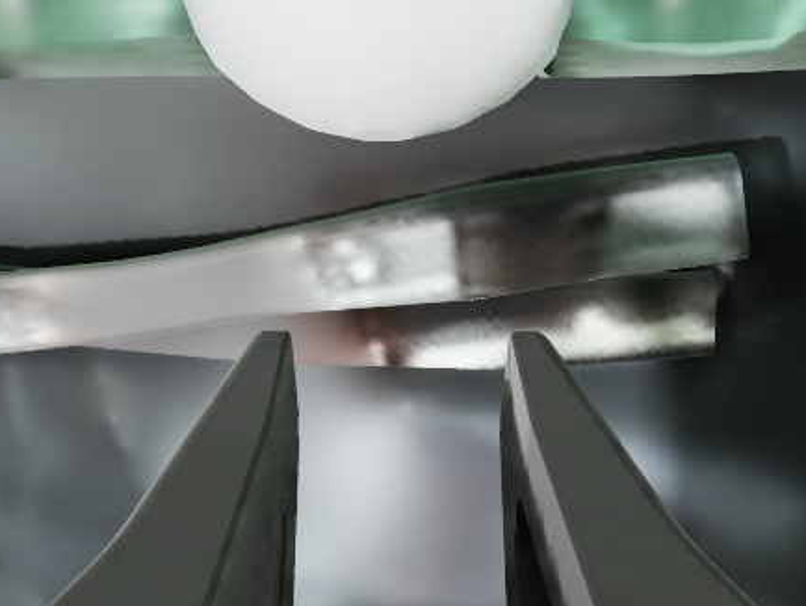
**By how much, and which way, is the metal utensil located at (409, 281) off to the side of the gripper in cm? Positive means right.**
+0.2

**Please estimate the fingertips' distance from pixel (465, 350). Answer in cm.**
9.7

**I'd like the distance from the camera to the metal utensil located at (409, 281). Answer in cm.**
17.5

